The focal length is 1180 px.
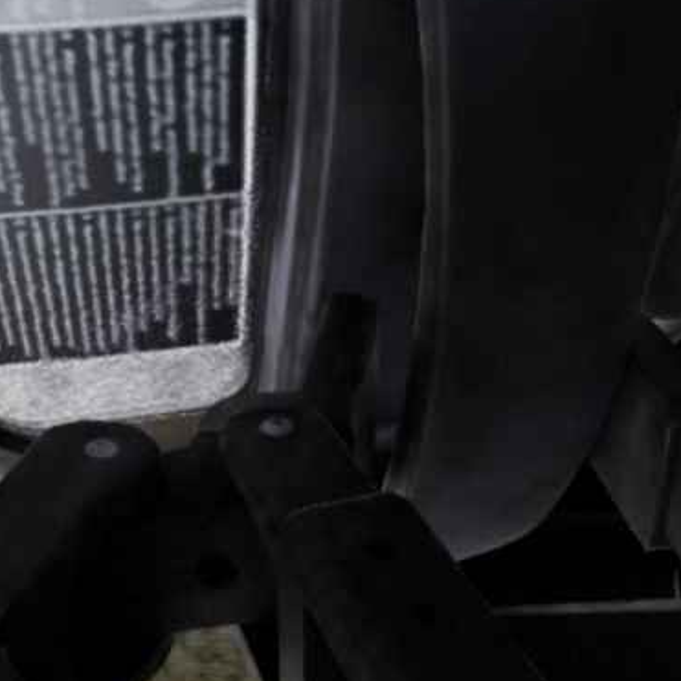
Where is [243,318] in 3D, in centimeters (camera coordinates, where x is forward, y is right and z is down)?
(19.8, -1.6, -0.4)

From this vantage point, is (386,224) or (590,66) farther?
(386,224)

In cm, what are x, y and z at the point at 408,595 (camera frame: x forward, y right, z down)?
(9.2, 0.5, 2.0)

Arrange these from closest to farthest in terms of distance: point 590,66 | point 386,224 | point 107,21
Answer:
point 590,66
point 107,21
point 386,224

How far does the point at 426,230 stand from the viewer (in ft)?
0.418

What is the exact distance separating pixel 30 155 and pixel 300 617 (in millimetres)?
87

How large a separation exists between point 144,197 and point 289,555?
83mm

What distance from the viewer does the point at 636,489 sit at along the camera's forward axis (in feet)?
0.489

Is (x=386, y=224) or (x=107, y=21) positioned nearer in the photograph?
(x=107, y=21)

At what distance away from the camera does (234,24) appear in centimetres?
15.2

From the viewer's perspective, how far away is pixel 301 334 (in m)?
0.188

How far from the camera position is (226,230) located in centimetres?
18.0

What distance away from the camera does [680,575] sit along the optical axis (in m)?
0.140

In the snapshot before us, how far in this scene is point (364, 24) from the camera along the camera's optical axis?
0.144 m

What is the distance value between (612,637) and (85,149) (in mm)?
99

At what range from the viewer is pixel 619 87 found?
0.390 feet

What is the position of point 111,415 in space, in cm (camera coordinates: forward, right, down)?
(21.5, -4.2, 1.4)

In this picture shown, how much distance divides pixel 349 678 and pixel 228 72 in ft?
0.306

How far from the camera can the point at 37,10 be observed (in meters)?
0.145

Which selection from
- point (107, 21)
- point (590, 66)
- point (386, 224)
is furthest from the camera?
point (386, 224)

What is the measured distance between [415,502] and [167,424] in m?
0.080
